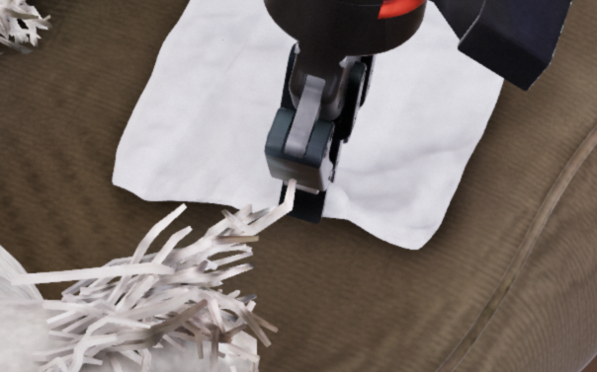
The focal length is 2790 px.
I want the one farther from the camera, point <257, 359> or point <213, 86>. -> Point <213, 86>.
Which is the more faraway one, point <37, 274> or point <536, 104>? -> Point <536, 104>.
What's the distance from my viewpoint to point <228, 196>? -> 1.36 m.
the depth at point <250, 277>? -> 1.37 m.
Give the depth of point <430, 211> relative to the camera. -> 1.36 m.
